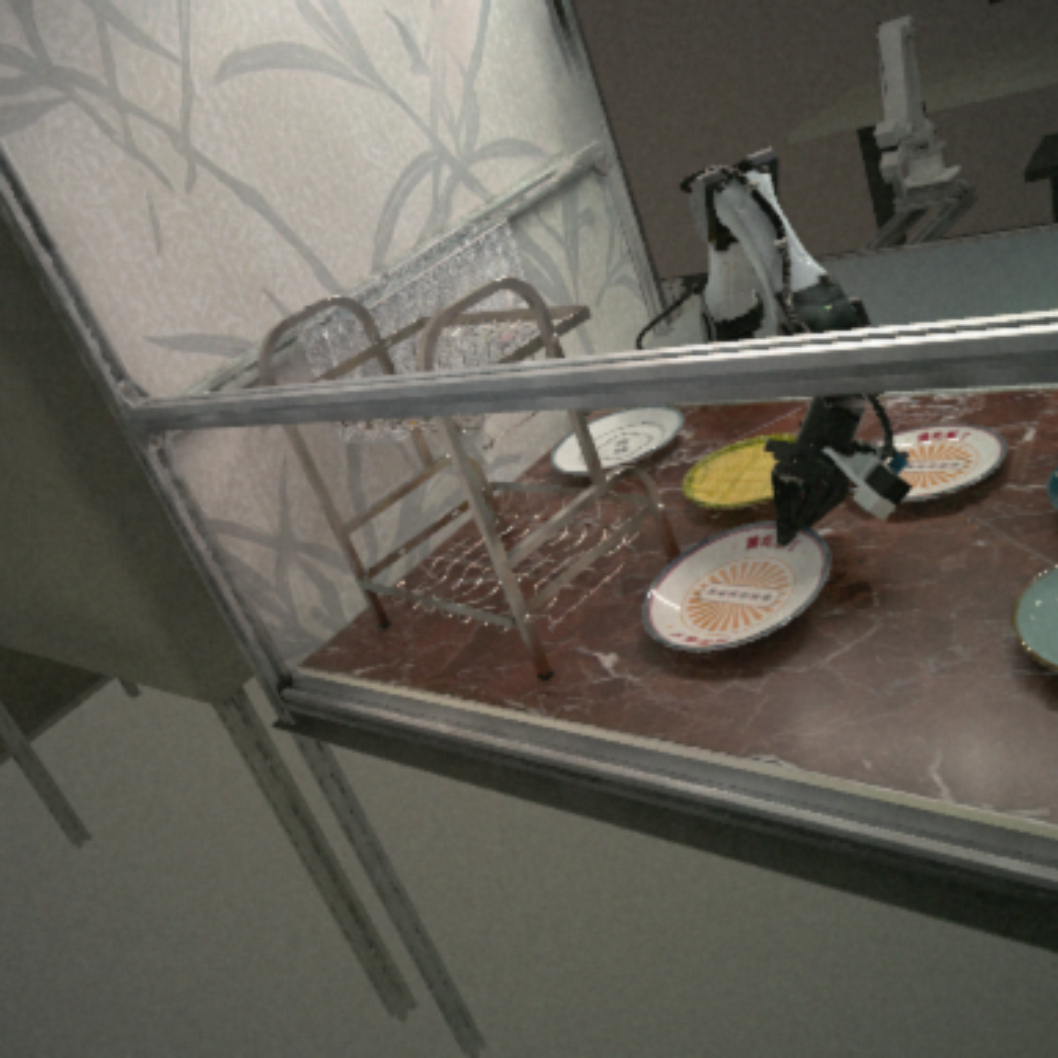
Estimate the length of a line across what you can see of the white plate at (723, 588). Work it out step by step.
Real size: about 20.5 cm
Edges: (647, 631), (826, 542)
Apparent size = sqrt((826 - 647)^2 + (631 - 542)^2) = 200 px
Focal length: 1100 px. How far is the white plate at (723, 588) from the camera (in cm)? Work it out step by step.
Distance from the camera = focal length * real size / apparent size = 1100 * 20.5 / 200 = 112.8 cm
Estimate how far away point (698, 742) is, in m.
0.999
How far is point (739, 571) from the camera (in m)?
1.192
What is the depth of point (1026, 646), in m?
0.915
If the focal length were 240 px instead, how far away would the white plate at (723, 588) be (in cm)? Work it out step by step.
Distance from the camera = focal length * real size / apparent size = 240 * 20.5 / 200 = 24.6 cm
